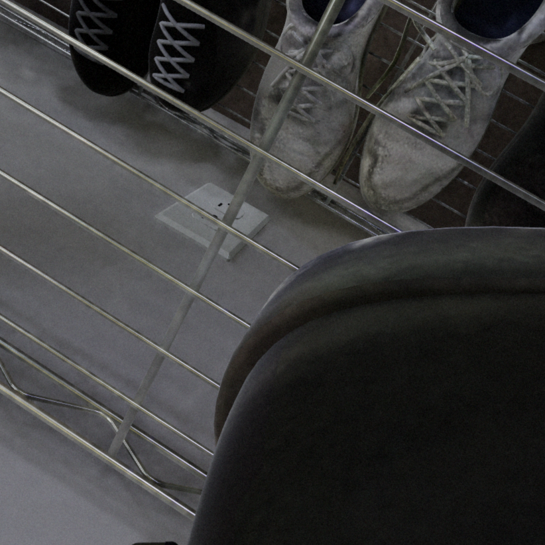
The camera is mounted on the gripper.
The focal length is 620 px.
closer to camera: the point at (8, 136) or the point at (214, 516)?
The point at (214, 516) is in front.
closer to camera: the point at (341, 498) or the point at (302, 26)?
The point at (341, 498) is in front.
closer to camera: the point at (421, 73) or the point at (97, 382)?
The point at (97, 382) is in front.
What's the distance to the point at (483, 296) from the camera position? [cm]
The camera is 10.3 cm from the point at (483, 296).
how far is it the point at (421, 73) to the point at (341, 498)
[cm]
I'd say 49.6 cm.
